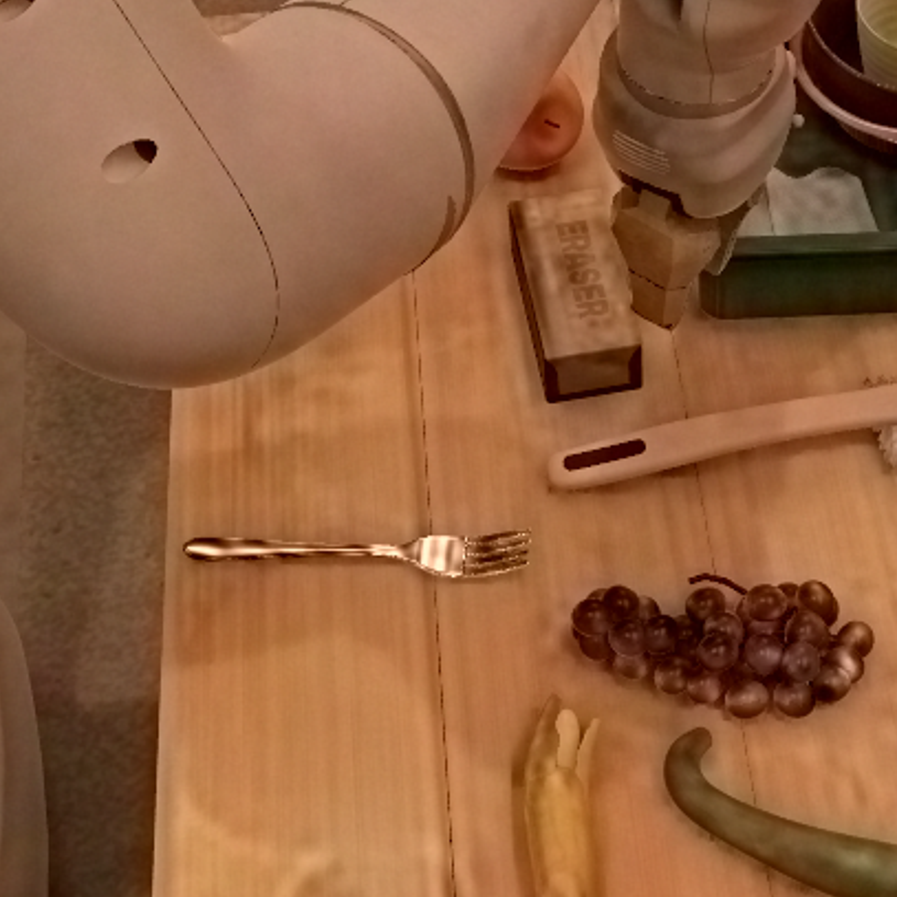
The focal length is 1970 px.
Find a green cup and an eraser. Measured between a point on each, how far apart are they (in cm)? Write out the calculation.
Green cup: pixel (895, 18), depth ~ 126.4 cm
Eraser: pixel (598, 316), depth ~ 112.6 cm
Gap in the image plane ~ 27.7 cm
Depth gap = 126.4 - 112.6 = 13.8 cm
Total distance = sqrt(gap in the image plane**2 + depth gap**2) = sqrt(27.7**2 + 13.8**2) = 30.9 cm
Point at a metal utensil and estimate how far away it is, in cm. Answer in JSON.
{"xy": [433, 554], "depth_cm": 107.3}
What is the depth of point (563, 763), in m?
0.97
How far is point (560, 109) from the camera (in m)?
1.22
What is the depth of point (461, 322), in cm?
118.0
